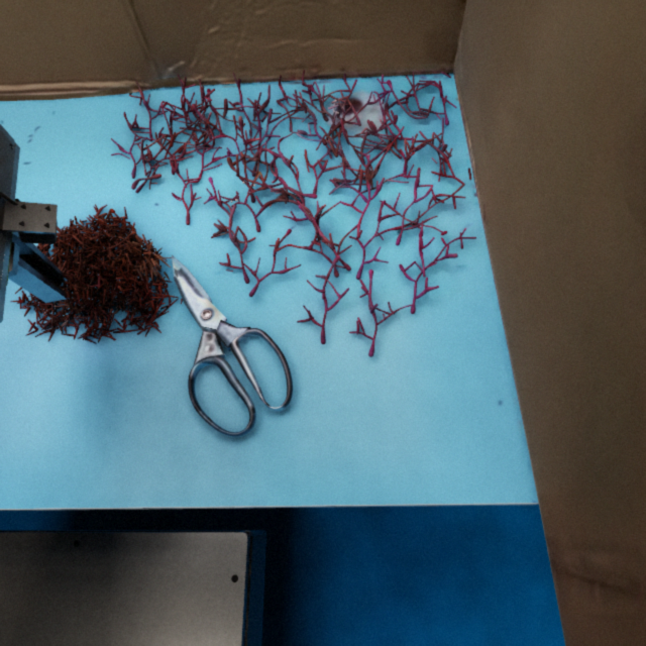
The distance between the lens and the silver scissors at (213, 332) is 45.7 cm.
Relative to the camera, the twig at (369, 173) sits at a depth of 51.7 cm.
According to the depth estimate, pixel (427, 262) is 48.4 cm from the camera.
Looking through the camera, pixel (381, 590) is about 100.7 cm away.
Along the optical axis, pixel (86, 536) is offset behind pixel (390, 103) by 10.7 cm.
